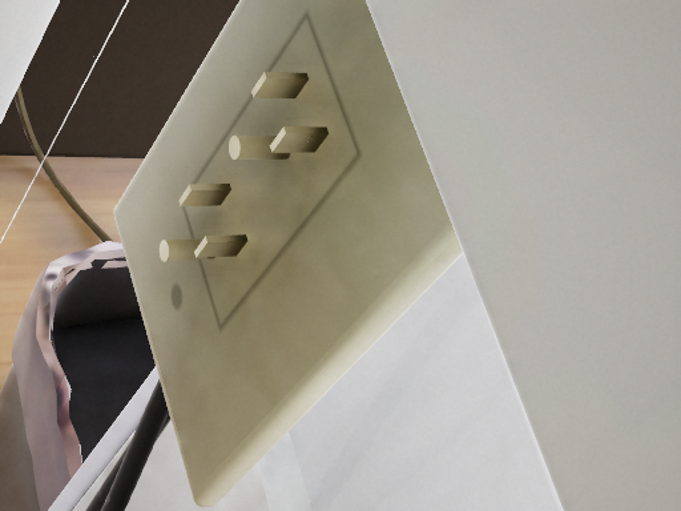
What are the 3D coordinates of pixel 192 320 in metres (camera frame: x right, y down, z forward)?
(-0.033, 0.014, 0.327)

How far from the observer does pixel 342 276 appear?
27.3 cm

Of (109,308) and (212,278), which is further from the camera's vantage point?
(109,308)

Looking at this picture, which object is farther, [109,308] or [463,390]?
[109,308]

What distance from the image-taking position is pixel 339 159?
0.27m

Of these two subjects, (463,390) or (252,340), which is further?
(463,390)

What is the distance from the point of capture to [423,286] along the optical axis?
0.26 metres

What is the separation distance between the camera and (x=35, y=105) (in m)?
1.61

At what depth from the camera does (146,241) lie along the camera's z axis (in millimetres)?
346

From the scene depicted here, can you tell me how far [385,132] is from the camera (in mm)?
259

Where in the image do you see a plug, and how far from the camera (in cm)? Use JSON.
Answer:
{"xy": [256, 144], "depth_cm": 28.3}

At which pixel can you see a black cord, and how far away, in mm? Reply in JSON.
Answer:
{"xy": [146, 433], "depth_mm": 395}

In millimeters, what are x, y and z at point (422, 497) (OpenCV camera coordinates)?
(20, 59, 353)

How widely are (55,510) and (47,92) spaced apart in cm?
108.5

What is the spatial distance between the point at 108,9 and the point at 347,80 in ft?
4.94

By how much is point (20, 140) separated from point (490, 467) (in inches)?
51.65

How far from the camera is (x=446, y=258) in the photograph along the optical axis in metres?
0.25

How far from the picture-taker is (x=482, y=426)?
33.1 centimetres

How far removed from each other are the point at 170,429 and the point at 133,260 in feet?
0.52
